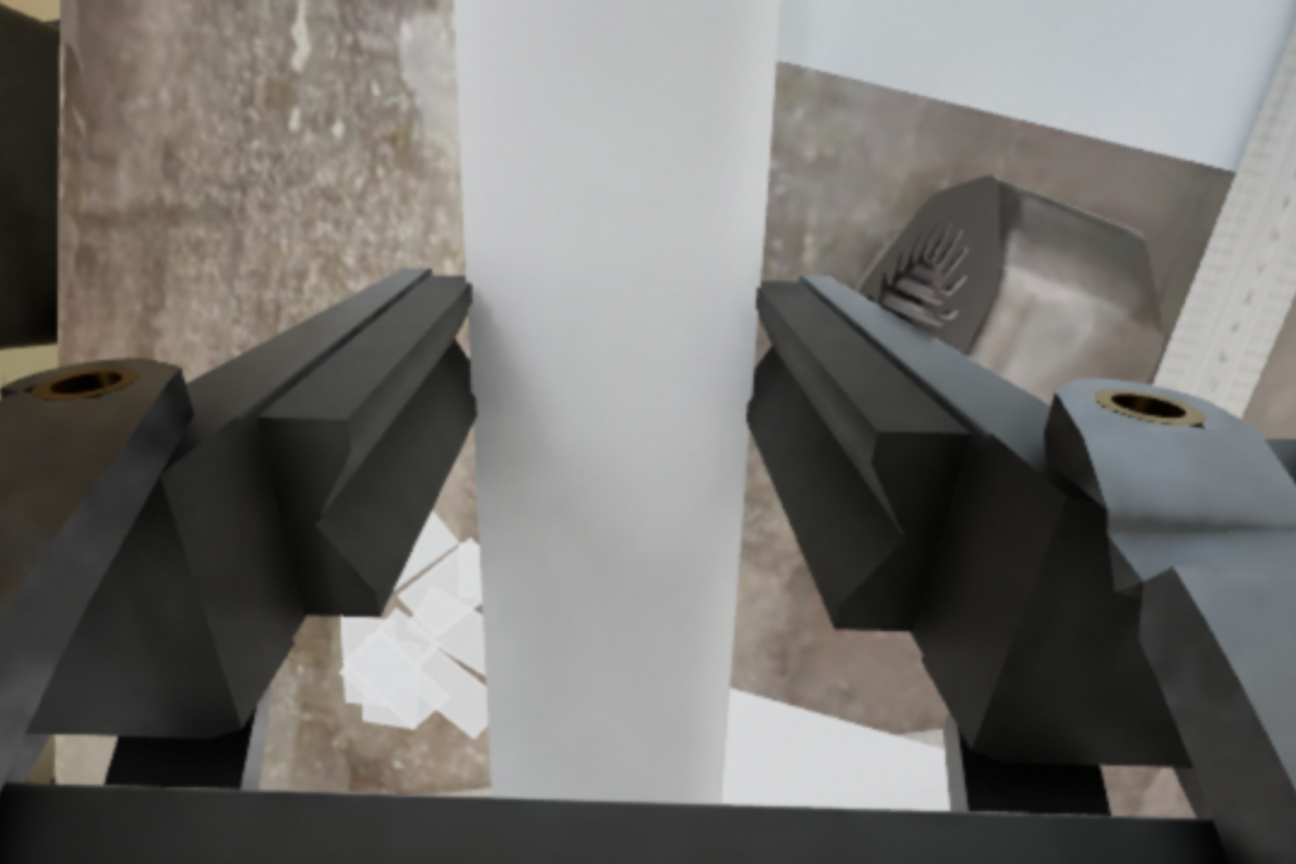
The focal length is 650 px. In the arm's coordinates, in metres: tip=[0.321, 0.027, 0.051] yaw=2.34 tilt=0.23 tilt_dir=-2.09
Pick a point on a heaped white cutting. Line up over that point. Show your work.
Heaped white cutting: at (385, 656)
Going straight down, the gripper lands at: (638, 309)
Gap right in the picture ≈ -0.102 m
Gap up in the picture ≈ -0.145 m
Picture right, in the arm's axes = (cos(yaw), sin(yaw)) = (cos(2.34), sin(2.34)) = (-0.696, 0.718)
Picture up, in the arm's axes = (-sin(yaw), cos(yaw)) = (-0.718, -0.696)
Move = gap right × picture right + gap up × picture up = -0.102 × (-0.696, 0.718) + (-0.145) × (-0.718, -0.696) = (0.175, 0.028) m
New position = tip + move = (0.321, 0.027) + (0.175, 0.028) = (0.496, 0.055) m
Distance to move = √(0.175² + 0.028²) = 0.177 m
Already lined up (within 0.02 m)? 0.177 ≥ 0.02, so no
